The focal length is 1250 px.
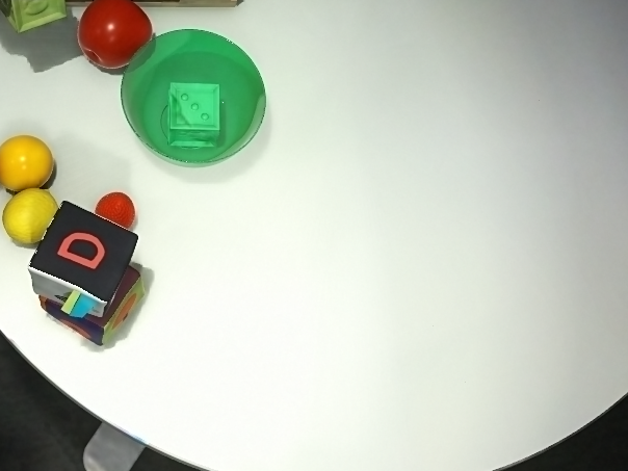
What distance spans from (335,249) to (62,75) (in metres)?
0.358

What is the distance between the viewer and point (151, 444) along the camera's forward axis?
129.1 cm

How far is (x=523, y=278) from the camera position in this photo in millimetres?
1415

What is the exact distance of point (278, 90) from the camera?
1.425 meters

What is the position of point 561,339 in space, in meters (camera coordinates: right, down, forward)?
(0.279, 0.117, 1.403)

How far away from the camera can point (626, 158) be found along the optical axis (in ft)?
4.855

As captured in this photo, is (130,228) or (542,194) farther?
(542,194)

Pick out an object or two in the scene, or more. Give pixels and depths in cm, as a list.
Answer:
- block (203, 108): 134.6 cm
- green bowl (149, 127): 137.6 cm
- red apple (122, 20): 133.4 cm
- green cube (20, 18): 122.5 cm

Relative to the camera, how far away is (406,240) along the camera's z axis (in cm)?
140.2

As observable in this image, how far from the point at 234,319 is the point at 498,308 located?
29.8 centimetres

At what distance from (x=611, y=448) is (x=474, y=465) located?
884mm

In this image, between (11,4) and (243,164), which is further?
(243,164)

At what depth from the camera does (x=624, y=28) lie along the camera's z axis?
1529 millimetres

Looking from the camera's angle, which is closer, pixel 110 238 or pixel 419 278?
pixel 110 238

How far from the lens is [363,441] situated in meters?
1.331

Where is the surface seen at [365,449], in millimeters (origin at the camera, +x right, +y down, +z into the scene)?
(55, 228, 1329)

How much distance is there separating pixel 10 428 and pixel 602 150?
105.0 centimetres

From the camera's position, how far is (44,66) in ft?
4.542
